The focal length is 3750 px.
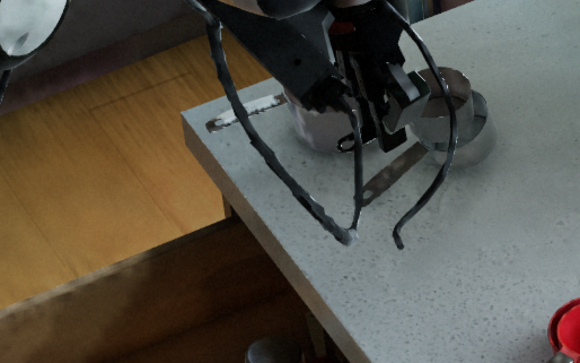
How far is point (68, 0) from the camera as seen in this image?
91.26 inches

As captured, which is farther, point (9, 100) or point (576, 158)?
point (9, 100)

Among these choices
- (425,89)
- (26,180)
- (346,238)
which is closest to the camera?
(346,238)

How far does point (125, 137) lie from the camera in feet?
14.687

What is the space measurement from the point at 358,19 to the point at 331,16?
0.075ft

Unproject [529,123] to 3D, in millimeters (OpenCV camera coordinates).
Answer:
(192, -46, 2997)

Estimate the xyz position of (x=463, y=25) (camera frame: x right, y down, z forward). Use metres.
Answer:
(0.143, -0.129, 3.102)

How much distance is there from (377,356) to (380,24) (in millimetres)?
249

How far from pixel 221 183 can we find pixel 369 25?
0.289m

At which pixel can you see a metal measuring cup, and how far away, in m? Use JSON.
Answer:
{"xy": [282, 361], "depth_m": 2.991}

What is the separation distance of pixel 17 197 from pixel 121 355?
1363 mm

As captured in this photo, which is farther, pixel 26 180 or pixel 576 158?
pixel 26 180

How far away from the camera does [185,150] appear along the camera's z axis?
4.446 meters

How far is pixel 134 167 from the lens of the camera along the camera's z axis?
14.540 ft

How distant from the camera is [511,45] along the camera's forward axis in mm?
3075

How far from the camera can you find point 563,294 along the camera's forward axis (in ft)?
9.317

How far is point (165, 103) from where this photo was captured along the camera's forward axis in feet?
14.824

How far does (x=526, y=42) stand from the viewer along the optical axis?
121.13 inches
